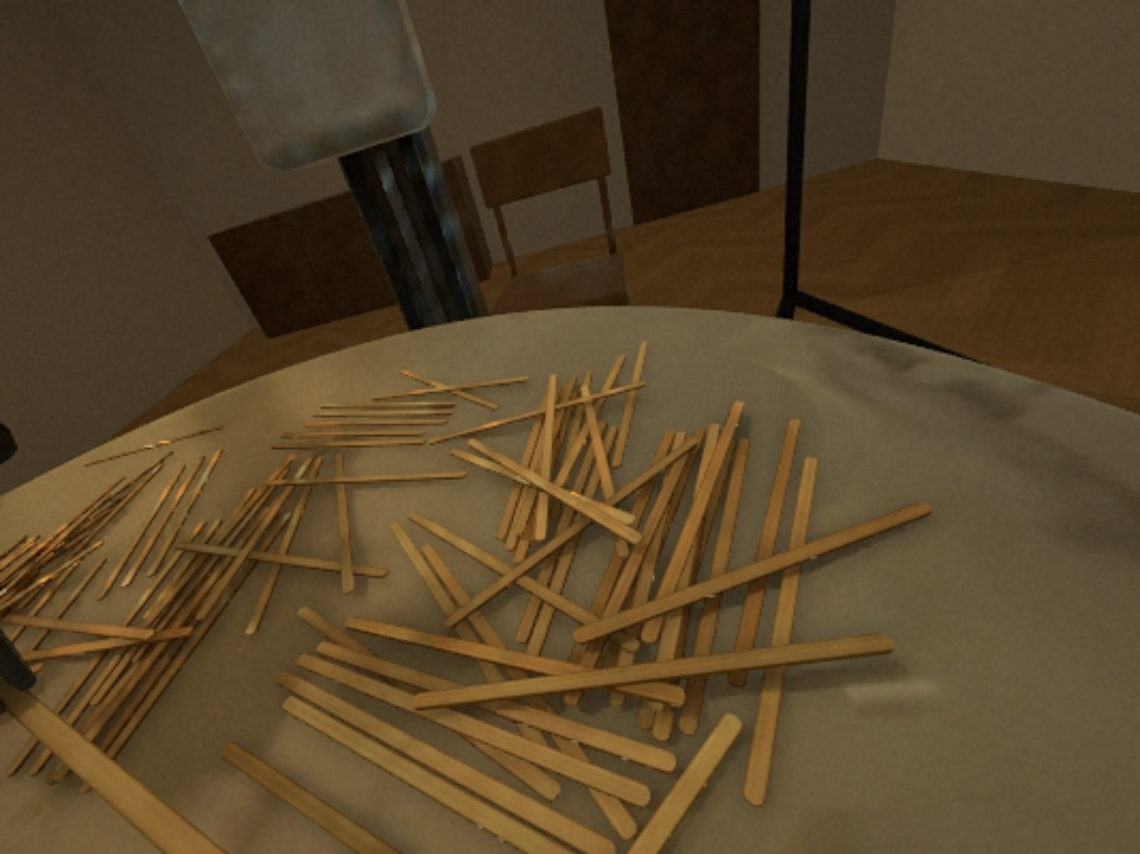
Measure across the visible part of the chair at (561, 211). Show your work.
Real size ≈ 33.9 cm
Edge pixels: (496, 220), (609, 206)
Size in pixels = sqrt((609 - 496)^2 + (220 - 206)^2) = 114 px
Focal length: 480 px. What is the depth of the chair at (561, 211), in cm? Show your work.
Depth = focal length * real size / size in pixels = 480 * 33.9 / 114 = 142.7 cm
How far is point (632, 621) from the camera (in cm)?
14.6
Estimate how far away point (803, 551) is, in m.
0.16
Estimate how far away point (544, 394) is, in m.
0.30
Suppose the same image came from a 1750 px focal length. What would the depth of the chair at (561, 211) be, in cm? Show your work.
Depth = focal length * real size / size in pixels = 1750 * 33.9 / 114 = 520.4 cm
